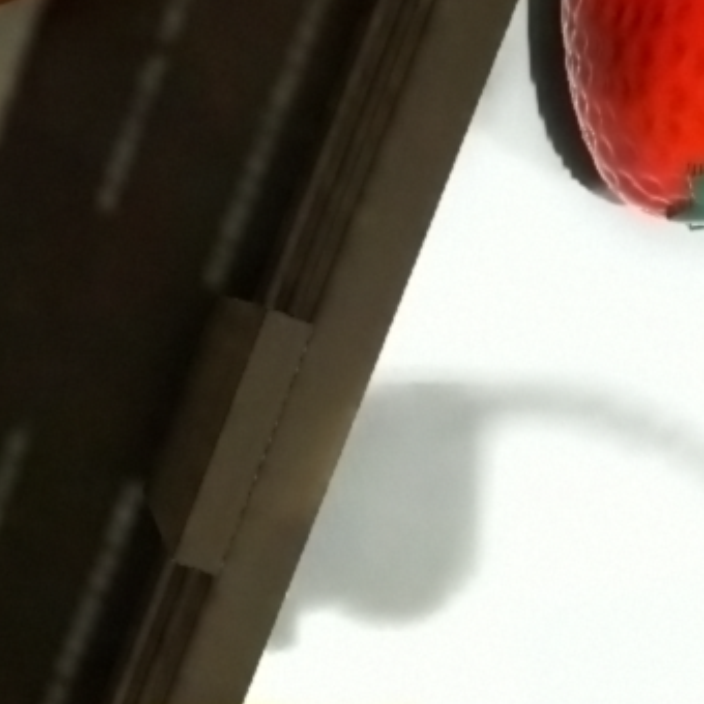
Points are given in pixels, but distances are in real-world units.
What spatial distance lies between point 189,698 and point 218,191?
0.253ft

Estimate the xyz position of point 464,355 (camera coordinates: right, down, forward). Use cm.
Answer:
(1.7, 0.1, 22.4)

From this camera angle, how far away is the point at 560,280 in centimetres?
22.6

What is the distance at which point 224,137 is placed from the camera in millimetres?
209

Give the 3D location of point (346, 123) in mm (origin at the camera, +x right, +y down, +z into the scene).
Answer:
(-1, -29, 191)

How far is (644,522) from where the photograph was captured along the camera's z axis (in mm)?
232

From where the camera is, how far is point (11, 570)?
0.207 metres

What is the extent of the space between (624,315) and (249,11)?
2.85 inches

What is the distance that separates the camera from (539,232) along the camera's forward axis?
22.5 centimetres

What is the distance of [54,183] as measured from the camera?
0.205m

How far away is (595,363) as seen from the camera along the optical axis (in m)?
0.229

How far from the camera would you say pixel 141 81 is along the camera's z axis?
0.206 meters

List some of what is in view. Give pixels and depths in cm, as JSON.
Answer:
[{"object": "small red strawberry toy", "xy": [678, 38], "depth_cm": 18.7}]
